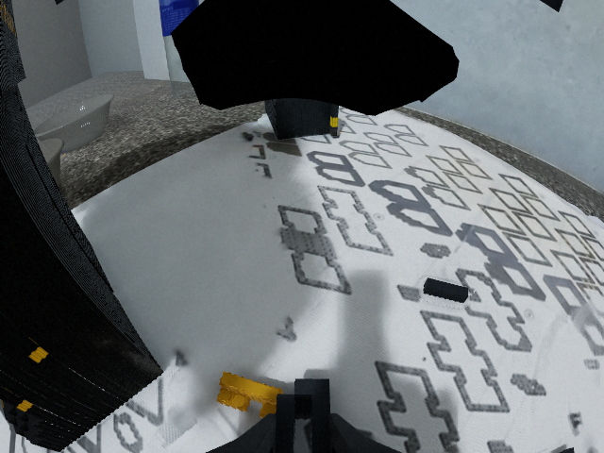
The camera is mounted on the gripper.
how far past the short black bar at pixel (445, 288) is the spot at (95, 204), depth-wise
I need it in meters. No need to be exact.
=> 0.08m more distance.
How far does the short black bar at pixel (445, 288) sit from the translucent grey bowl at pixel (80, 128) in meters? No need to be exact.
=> Around 0.50m, point to point.
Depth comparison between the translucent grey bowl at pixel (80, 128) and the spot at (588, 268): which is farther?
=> The translucent grey bowl at pixel (80, 128) is the farther one.
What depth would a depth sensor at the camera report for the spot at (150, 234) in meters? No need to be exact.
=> It's about 0.21m away.
